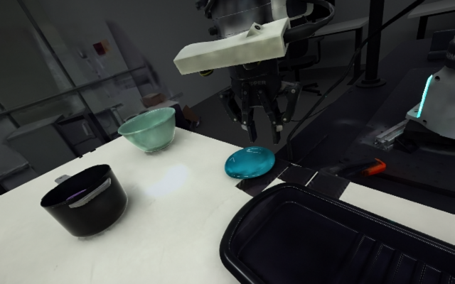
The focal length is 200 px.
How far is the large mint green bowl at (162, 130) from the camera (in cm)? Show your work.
Physical size ≈ 13.4 cm
Edges: (128, 140), (175, 122)
Size in the image = √((175 - 128)² + (140 - 122)²) = 50 px
Depth = focal length × physical size / size in the image = 200 × 13.4 / 50 = 53.6 cm
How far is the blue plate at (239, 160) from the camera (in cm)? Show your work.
Physical size ≈ 10.4 cm
Edges: (224, 167), (275, 157)
Size in the image = √((275 - 224)² + (167 - 157)²) = 52 px
Depth = focal length × physical size / size in the image = 200 × 10.4 / 52 = 40.0 cm
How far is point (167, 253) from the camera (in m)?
0.286
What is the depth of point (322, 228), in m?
0.258
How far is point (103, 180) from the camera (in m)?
0.345
